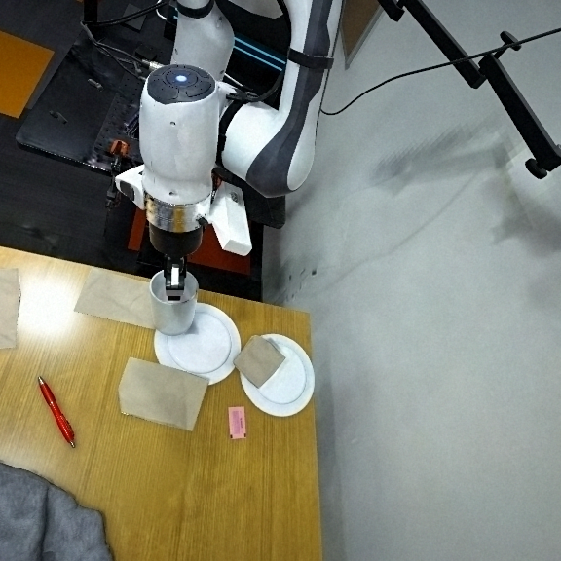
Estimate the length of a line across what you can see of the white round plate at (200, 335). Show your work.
Real size ≈ 16.3 cm
Opposite edges: (185, 371), (213, 306)
Size in the image = √((213 - 185)² + (371 - 306)²) = 71 px
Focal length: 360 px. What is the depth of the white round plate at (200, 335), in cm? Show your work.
Distance from the camera = focal length · real size / size in the image = 360 · 16.3 / 71 = 82.6 cm
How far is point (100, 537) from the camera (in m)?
0.546
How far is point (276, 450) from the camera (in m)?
0.744
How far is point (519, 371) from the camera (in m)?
0.586
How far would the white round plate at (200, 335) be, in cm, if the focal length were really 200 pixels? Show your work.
Distance from the camera = focal length · real size / size in the image = 200 · 16.3 / 71 = 45.9 cm
